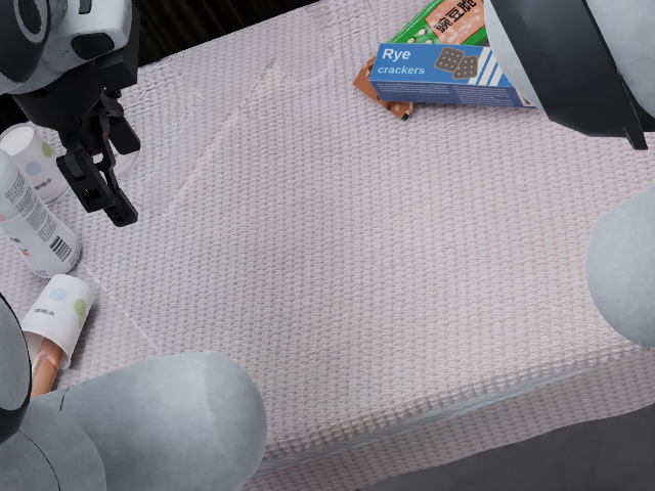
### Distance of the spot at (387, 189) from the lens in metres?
1.63 m

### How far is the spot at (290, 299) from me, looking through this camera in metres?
1.59 m

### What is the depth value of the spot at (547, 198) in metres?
1.54 m

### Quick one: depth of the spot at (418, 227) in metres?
1.58 m

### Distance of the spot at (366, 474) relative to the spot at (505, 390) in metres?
0.18 m

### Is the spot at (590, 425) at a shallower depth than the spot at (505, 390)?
No

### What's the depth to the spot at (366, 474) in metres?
1.51 m

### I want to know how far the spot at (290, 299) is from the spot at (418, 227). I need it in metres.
0.16 m

